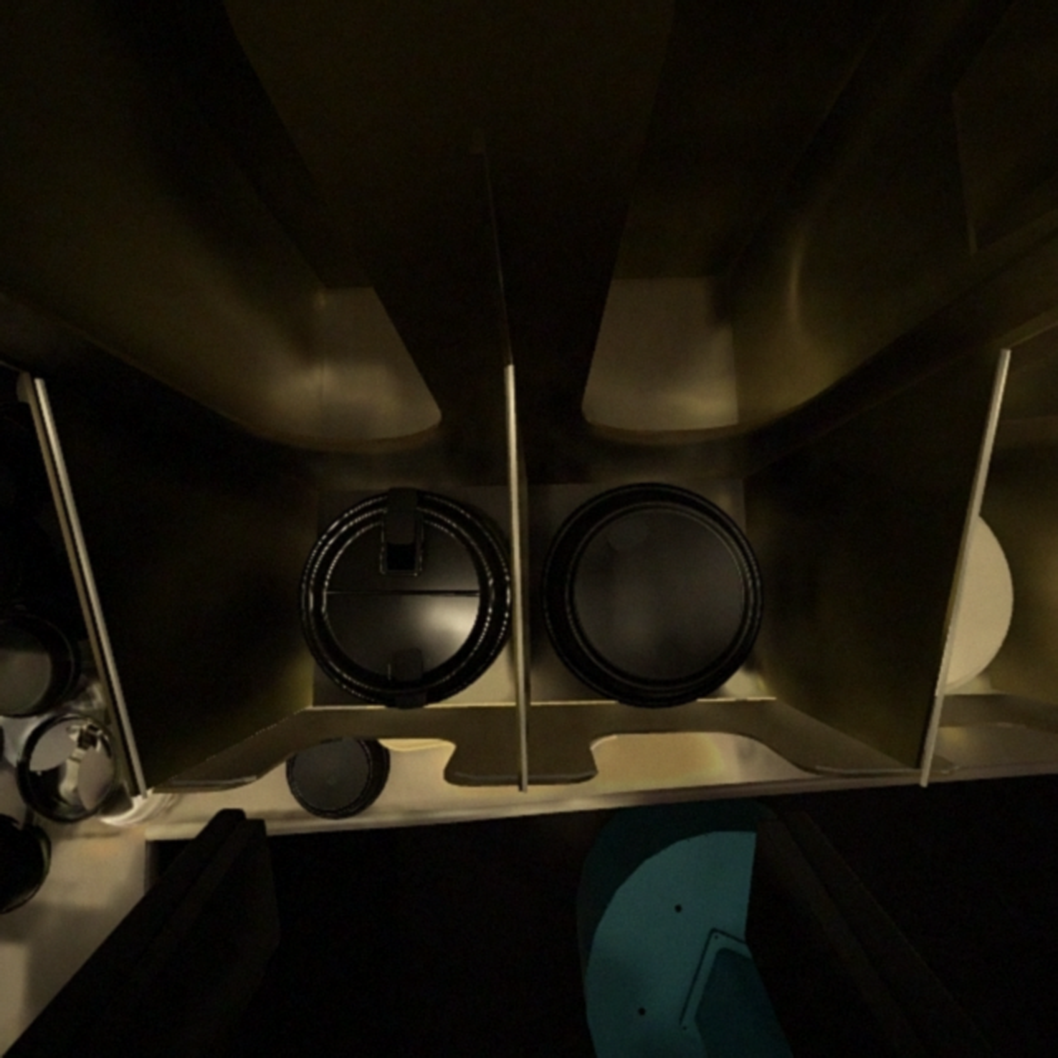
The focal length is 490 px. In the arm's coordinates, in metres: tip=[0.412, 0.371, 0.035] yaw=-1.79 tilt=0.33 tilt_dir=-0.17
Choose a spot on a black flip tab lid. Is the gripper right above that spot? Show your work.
Black flip tab lid: pixel (397, 543)
Going straight down, the gripper lands at: (522, 760)
Error right in the picture ≈ -0.052 m
Error up in the picture ≈ 0.060 m
Picture right, in the arm's axes = (cos(yaw), sin(yaw)) = (cos(-1.79), sin(-1.79)) = (-0.217, -0.976)
Picture up, in the arm's axes = (-sin(yaw), cos(yaw)) = (0.976, -0.217)
Move = error right * picture right + error up * picture up = -0.052 * (-0.217, -0.976) + 0.060 * (0.976, -0.217) = (0.070, 0.038) m
Target = tip + move = (0.412, 0.371) + (0.070, 0.038) = (0.482, 0.409) m
Length of the move = sqrt(0.070^2 + 0.038^2) = 0.080 m
Lined up (within 0.02 m)? 0.080 >= 0.02, so no
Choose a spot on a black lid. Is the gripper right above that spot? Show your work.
Black lid: pixel (617, 622)
Going straight down, the gripper lands at: (522, 760)
Error right in the picture ≈ 0.033 m
Error up in the picture ≈ 0.030 m
Picture right, in the arm's axes = (cos(yaw), sin(yaw)) = (cos(-1.79), sin(-1.79)) = (-0.217, -0.976)
Picture up, in the arm's axes = (-sin(yaw), cos(yaw)) = (0.976, -0.217)
Move = error right * picture right + error up * picture up = 0.033 * (-0.217, -0.976) + 0.030 * (0.976, -0.217) = (0.022, -0.039) m
Target = tip + move = (0.412, 0.371) + (0.022, -0.039) = (0.434, 0.332) m
Length of the move = sqrt(0.022^2 + (-0.039)^2) = 0.045 m
Lined up (within 0.02 m)? 0.045 >= 0.02, so no
